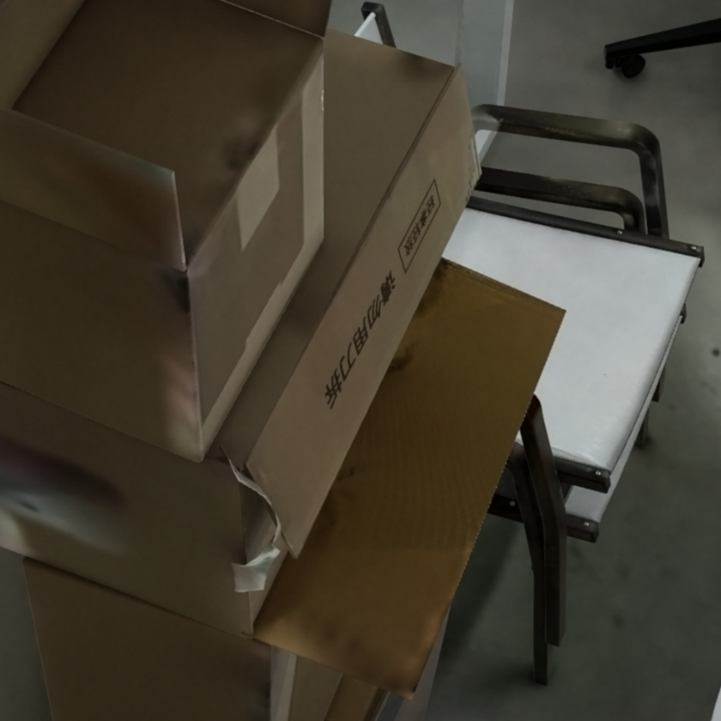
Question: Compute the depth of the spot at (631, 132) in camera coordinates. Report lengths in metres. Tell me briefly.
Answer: Close to 3.40 m.

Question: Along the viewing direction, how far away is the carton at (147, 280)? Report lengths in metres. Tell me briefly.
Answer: Around 1.89 m.

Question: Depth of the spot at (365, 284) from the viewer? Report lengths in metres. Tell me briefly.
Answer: 2.25 m or so.

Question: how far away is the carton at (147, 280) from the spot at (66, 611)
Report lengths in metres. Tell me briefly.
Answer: I'd say 0.68 m.

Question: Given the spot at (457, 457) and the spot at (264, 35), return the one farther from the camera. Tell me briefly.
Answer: Looks like the spot at (457, 457).

